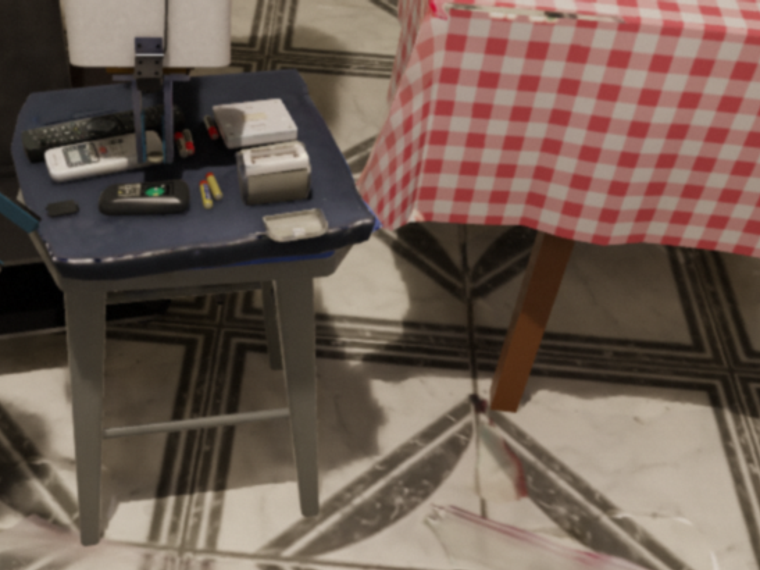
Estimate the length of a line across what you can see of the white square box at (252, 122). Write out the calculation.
Real span ≈ 8.7 cm
Edge pixels: (218, 127), (291, 118)
Span in the image = √((291 − 218)² + (127 − 118)²) = 74 px
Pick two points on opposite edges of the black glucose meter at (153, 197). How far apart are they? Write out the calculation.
Real span ≈ 9.7 cm
Edge pixels: (98, 202), (190, 195)
Span in the image = √((190 − 98)² + (202 − 195)²) = 92 px
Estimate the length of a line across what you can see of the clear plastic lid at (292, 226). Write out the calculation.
Real span ≈ 6.5 cm
Edge pixels: (266, 230), (327, 221)
Span in the image = √((327 − 266)² + (230 − 221)²) = 62 px
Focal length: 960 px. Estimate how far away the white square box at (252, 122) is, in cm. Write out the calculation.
Distance from the camera = focal length × real span / span in the image = 960 × 8.7 / 74 = 112.9 cm
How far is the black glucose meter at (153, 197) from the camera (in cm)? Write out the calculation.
Distance from the camera = focal length × real span / span in the image = 960 × 9.7 / 92 = 101.2 cm
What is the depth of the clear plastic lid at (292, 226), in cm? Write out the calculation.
Distance from the camera = focal length × real span / span in the image = 960 × 6.5 / 62 = 100.6 cm
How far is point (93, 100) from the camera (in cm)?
120.8
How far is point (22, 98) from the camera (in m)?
1.460
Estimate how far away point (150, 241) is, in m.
0.992
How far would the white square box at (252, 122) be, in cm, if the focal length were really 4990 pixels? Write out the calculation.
Distance from the camera = focal length × real span / span in the image = 4990 × 8.7 / 74 = 586.7 cm
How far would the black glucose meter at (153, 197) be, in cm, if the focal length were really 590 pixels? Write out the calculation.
Distance from the camera = focal length × real span / span in the image = 590 × 9.7 / 92 = 62.2 cm
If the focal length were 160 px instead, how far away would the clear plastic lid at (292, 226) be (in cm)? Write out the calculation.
Distance from the camera = focal length × real span / span in the image = 160 × 6.5 / 62 = 16.8 cm
